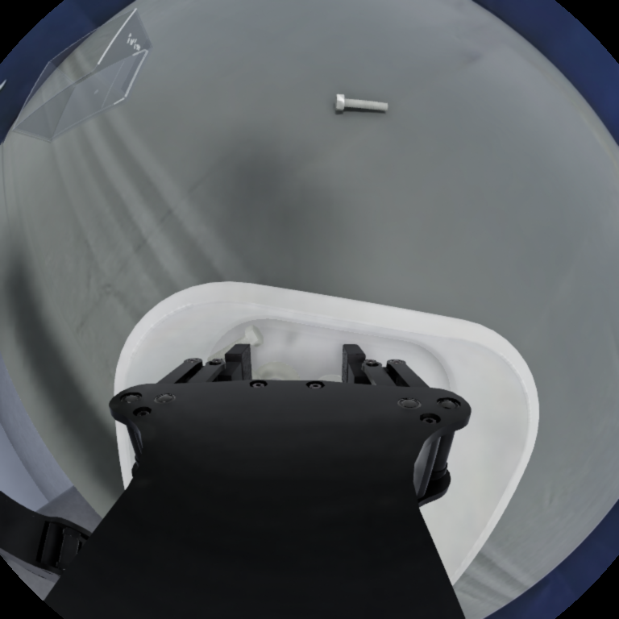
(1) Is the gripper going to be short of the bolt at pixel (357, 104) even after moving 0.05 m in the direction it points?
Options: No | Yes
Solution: No
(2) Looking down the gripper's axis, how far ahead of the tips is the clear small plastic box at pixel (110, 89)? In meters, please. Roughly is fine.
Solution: 0.02 m
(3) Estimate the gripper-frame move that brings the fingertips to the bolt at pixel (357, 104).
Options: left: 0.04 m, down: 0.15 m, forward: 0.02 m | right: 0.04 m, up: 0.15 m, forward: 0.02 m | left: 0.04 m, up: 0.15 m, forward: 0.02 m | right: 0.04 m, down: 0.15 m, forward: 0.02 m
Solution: right: 0.04 m, up: 0.15 m, forward: 0.02 m
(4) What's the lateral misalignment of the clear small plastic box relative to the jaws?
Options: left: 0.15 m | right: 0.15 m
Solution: left: 0.15 m
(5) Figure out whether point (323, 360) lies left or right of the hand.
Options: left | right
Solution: right
